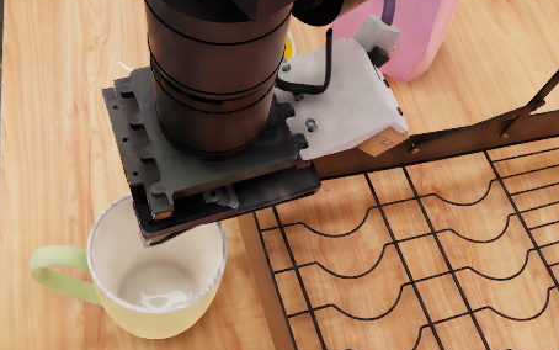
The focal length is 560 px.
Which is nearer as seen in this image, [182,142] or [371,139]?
[182,142]

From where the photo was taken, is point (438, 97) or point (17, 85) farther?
point (438, 97)

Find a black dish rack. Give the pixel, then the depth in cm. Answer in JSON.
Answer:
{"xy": [427, 143], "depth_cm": 46.1}

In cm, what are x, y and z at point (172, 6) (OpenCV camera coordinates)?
(-3.6, -5.6, 19.1)

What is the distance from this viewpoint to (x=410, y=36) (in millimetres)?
541

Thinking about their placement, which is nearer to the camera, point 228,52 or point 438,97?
point 228,52

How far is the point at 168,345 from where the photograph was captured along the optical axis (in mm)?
411

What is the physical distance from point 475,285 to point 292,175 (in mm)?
255

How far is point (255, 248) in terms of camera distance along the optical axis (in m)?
0.40

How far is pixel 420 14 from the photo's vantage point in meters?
0.52

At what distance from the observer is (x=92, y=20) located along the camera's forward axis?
54.7 centimetres

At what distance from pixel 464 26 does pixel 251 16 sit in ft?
1.77

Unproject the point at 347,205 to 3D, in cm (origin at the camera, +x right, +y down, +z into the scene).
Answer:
(6.1, 2.7, 49.9)

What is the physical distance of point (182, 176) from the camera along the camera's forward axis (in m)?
0.28

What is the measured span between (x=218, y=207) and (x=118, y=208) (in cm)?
9.4

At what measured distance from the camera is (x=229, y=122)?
0.25m

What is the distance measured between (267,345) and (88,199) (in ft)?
0.60

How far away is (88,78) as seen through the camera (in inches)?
20.20
